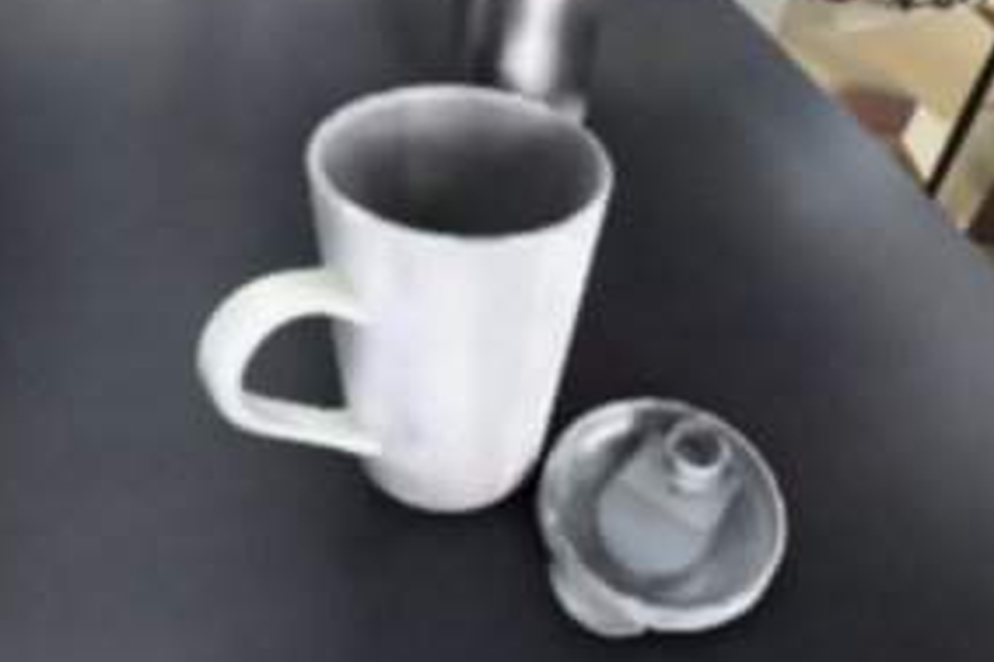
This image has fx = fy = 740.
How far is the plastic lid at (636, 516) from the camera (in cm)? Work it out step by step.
Actual size ≈ 8.8 cm
Endpoints: (539, 516), (784, 516)
Size in the image = 784 − 539 = 245 px
Distance = focal length × actual size / size in the image = 740 × 8.8 / 245 = 26.6 cm
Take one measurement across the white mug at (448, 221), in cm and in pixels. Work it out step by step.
Actual size ≈ 12.5 cm
Endpoints: (346, 447), (507, 94)
Size in the image = √((507 − 346)² + (447 − 94)²) = 388 px
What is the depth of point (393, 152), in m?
0.243
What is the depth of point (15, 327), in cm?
29.6
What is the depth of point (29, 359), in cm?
28.6
